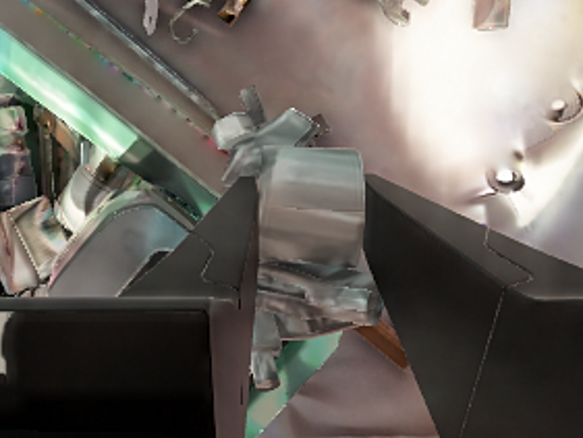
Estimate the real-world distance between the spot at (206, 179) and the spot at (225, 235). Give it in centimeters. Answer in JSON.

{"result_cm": 18.2}

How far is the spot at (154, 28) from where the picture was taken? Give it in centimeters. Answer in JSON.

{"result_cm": 21.7}

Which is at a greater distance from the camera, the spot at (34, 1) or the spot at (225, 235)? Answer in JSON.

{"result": "spot at (34, 1)"}

